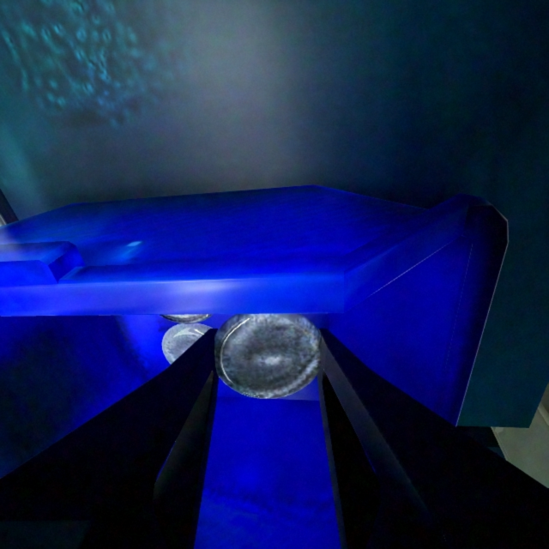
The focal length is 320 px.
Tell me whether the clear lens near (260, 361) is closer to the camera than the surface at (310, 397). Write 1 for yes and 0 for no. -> 1
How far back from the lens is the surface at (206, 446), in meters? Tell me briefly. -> The surface at (206, 446) sits about 0.096 meters away.
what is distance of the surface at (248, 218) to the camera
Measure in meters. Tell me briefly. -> Its depth is about 0.088 meters.
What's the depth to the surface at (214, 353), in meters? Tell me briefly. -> Maybe 0.104 meters.
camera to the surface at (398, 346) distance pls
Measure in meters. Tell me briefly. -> Somewhere near 0.099 meters.
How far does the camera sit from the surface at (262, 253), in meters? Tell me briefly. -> Roughly 0.064 meters from the viewpoint.
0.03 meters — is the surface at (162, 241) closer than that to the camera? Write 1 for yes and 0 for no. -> 0
